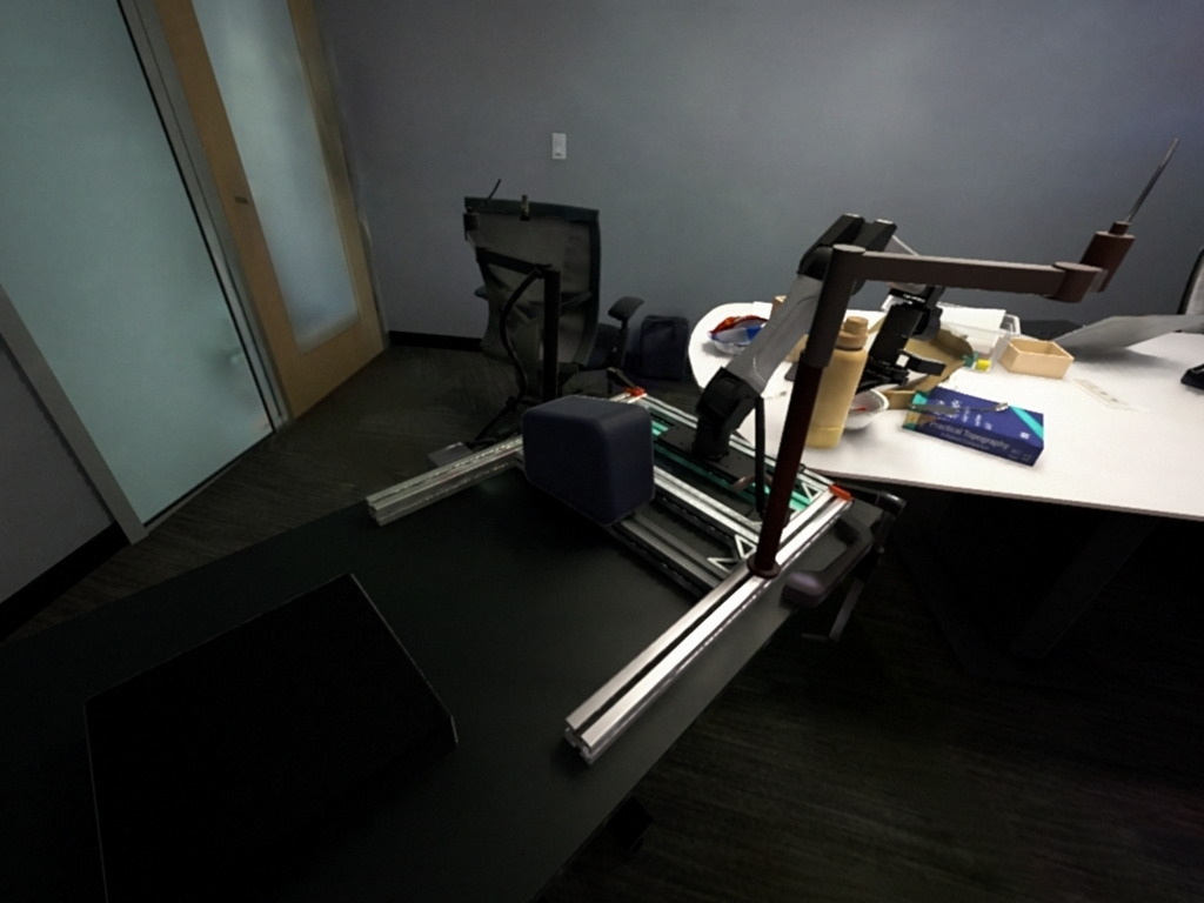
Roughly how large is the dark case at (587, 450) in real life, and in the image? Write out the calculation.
Real size ≈ 19.3 cm
Opposite edges: (585, 396), (590, 519)
Size in the image = √((590 - 585)² + (519 - 396)²) = 123 px
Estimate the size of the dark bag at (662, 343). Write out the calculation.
Real size ≈ 36.4 cm
Opposite edges: (659, 378), (666, 316)
Size in the image = √((666 - 659)² + (378 - 316)²) = 62 px
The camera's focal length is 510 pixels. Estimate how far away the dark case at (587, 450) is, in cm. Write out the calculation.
Distance = focal length · real size / size in the image = 510 · 19.3 / 123 = 80.0 cm
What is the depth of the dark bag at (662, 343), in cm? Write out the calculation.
Distance = focal length · real size / size in the image = 510 · 36.4 / 62 = 299.4 cm
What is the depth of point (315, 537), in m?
0.742
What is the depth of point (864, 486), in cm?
226.3
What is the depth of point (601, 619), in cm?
64.3
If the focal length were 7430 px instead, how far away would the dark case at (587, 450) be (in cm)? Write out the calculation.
Distance = focal length · real size / size in the image = 7430 · 19.3 / 123 = 1165.8 cm
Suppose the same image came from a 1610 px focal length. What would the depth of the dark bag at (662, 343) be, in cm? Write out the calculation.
Distance = focal length · real size / size in the image = 1610 · 36.4 / 62 = 945.2 cm
